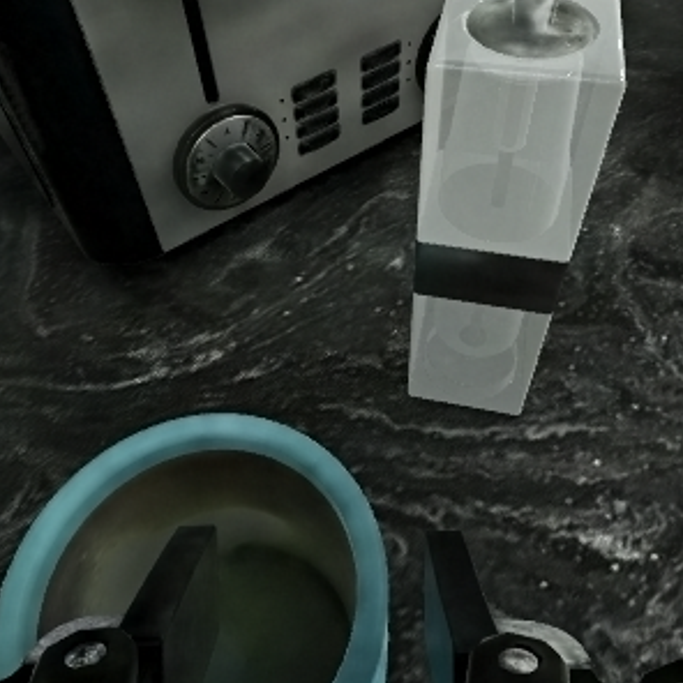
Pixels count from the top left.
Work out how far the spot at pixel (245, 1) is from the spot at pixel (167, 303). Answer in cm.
As the crow flies, the spot at pixel (245, 1) to the spot at pixel (167, 303) is 13.7 cm.
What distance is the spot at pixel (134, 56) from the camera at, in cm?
In this image, the depth of the spot at pixel (134, 56) is roughly 23.3 cm.
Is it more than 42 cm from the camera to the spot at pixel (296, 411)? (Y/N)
N
